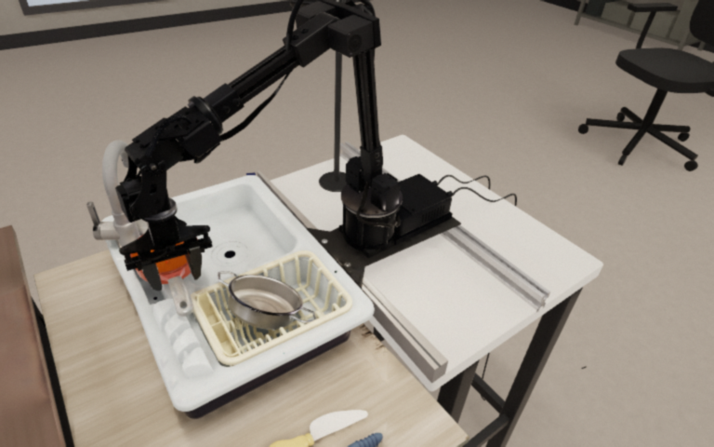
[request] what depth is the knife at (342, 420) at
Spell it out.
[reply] Sixty centimetres
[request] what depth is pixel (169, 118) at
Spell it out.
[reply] Forty-seven centimetres
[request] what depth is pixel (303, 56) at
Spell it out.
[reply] Fifty-four centimetres
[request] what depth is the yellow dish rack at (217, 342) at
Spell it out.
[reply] Fifty-eight centimetres
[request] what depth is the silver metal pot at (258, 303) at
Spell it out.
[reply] Sixty-six centimetres
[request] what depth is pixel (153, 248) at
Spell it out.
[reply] Fifty-five centimetres
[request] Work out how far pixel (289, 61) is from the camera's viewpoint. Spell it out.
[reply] Fifty-five centimetres
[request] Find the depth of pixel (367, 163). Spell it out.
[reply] Seventy-three centimetres
